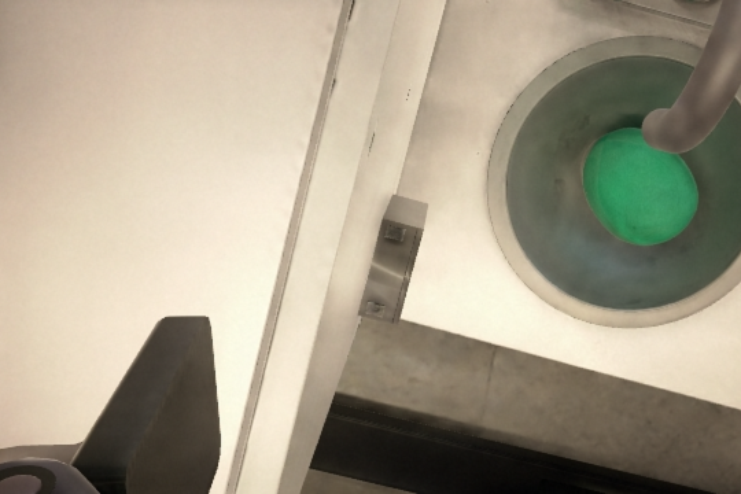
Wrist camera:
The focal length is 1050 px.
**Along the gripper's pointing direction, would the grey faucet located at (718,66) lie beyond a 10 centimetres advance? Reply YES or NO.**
YES.

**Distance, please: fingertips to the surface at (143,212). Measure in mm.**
Close to 99 millimetres.

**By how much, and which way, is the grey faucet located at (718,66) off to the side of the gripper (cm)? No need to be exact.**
From here, 10 centimetres right.

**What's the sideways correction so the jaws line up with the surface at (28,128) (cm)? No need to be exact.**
Best guess: 10 centimetres left.

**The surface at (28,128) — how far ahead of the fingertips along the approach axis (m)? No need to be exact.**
I'd say 0.07 metres.

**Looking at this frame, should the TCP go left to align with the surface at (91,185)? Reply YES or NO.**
YES.

